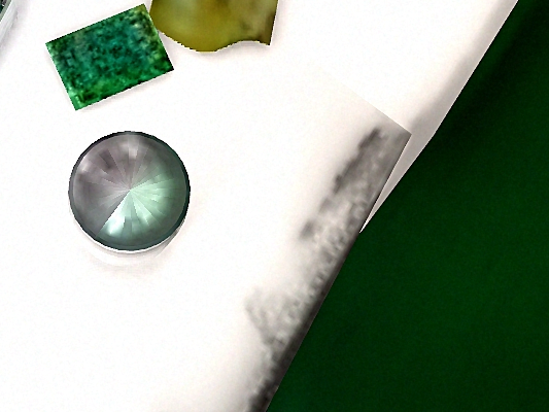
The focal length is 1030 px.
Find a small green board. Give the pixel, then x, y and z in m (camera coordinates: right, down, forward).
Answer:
[128, 39], at (-0.081, -0.092, 0.569)

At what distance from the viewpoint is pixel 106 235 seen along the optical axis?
0.447m

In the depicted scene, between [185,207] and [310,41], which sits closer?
[185,207]

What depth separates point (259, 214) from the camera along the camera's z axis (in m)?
0.576

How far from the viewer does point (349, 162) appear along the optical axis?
588mm

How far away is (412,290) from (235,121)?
0.462 ft

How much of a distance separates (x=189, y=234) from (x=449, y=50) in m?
0.187

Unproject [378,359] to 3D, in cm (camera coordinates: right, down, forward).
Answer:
(5.9, 8.7, 58.8)

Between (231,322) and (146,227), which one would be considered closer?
(146,227)

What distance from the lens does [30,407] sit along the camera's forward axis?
1.791ft

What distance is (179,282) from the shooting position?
0.565 metres

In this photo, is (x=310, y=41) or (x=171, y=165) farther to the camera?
(x=310, y=41)

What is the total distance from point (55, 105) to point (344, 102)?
16.2 cm

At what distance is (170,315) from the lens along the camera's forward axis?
0.563 meters

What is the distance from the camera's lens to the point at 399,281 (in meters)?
0.594

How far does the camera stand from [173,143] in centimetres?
57.3

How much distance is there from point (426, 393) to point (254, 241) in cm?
13.2

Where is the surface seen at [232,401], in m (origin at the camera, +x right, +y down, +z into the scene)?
(-0.023, 0.106, 0.563)
